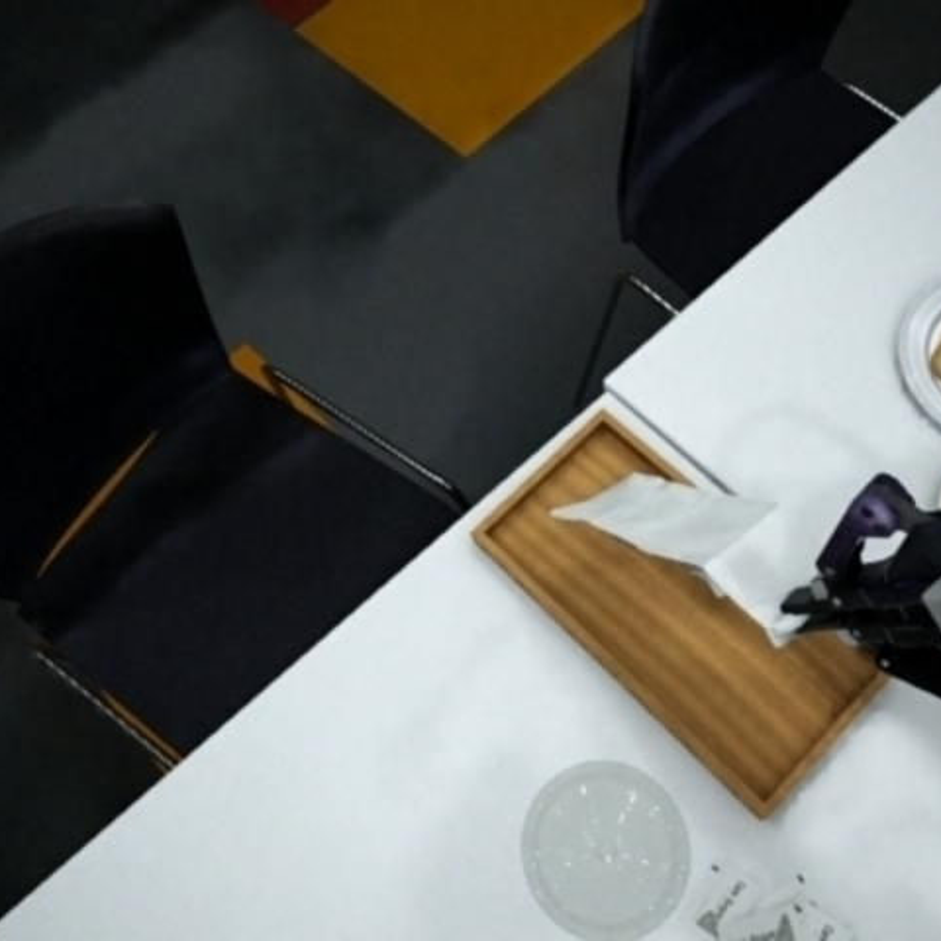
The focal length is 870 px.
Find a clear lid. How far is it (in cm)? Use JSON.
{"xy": [583, 845], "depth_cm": 61.6}
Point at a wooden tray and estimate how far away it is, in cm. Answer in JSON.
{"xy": [540, 477], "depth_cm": 74.3}
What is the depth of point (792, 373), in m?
0.784
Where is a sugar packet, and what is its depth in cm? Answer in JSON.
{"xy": [722, 904], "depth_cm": 62.4}
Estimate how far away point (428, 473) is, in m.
1.107
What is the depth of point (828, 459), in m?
0.749
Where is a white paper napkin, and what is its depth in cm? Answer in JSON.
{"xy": [724, 540], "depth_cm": 53.2}
